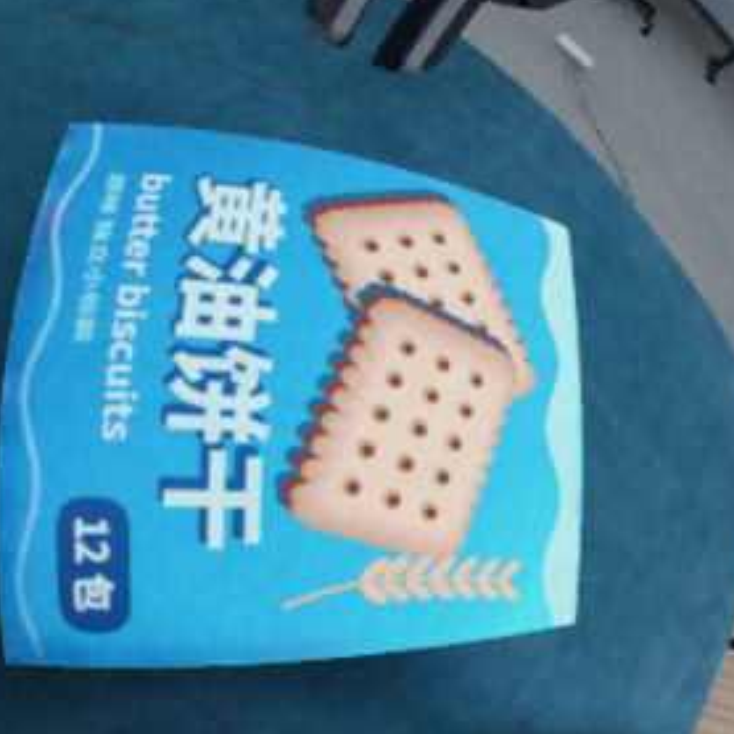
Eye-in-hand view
Depth difference? pixel (204, 170) vs. pixel (128, 397). Report lengths in centimeters. 2.0 centimetres
Depth difference? pixel (502, 479) vs. pixel (54, 539). Report lengths in centimeters. 4.4 centimetres
What's the distance to the blue cookie box at (378, 344) from the camera position (centimeters)? 12.8 centimetres
So how far away from us is pixel (220, 294) in this picture (centimeters)? 11.6 centimetres
Estimate the camera's range to pixel (38, 719). Report lengths in centimeters. 10.9 centimetres
What is the Euclidean distance between pixel (502, 479) and the blue cookie box at (378, 344) (centimeters)? 5.0 centimetres
Could you estimate how far pixel (128, 273) is from the camera (centimeters)? 10.9 centimetres
